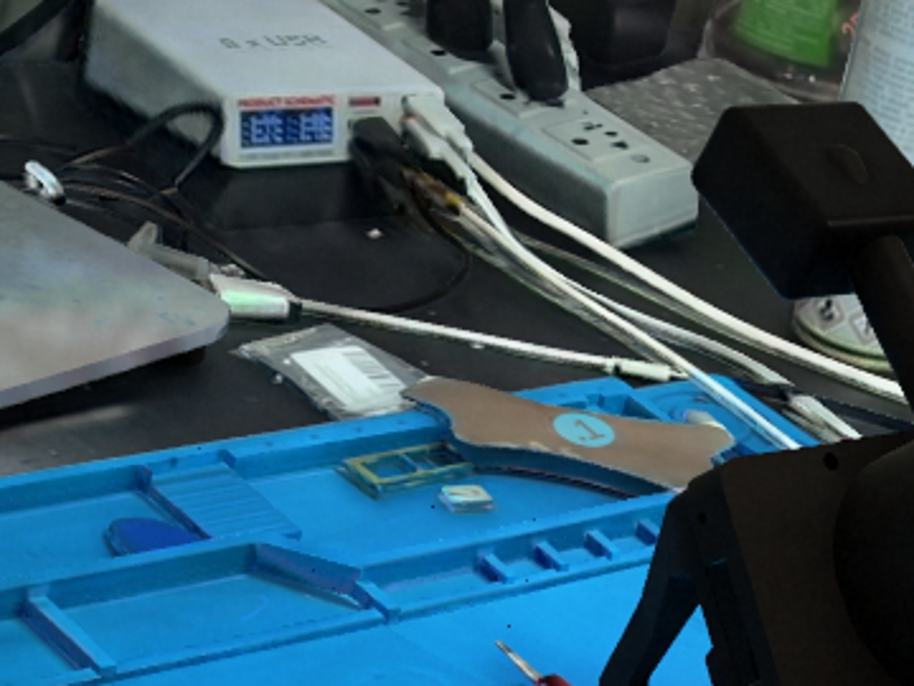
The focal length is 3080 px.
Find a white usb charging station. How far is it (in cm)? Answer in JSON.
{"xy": [326, 128], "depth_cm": 98.5}
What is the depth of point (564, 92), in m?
1.062
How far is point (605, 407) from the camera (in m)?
0.907
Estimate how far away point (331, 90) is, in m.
0.993
